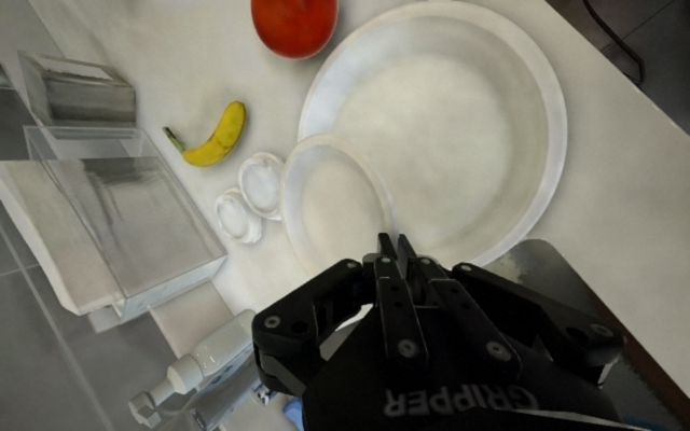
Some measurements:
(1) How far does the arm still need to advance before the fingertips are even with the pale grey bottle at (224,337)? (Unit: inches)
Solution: about 5.2 inches
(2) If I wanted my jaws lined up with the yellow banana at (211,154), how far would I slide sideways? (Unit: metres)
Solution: left 0.222 metres
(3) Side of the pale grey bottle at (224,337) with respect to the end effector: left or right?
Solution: left
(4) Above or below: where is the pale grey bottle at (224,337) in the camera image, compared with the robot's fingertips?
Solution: below
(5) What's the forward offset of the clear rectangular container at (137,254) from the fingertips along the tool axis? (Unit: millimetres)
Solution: about 141 millimetres
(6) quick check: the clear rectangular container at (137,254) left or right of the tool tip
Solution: left
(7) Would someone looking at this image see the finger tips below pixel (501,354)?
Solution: no
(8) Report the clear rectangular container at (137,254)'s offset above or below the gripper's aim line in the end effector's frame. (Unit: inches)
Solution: down 3.4 inches
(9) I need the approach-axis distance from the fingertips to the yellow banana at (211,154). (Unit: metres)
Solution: about 0.181 metres
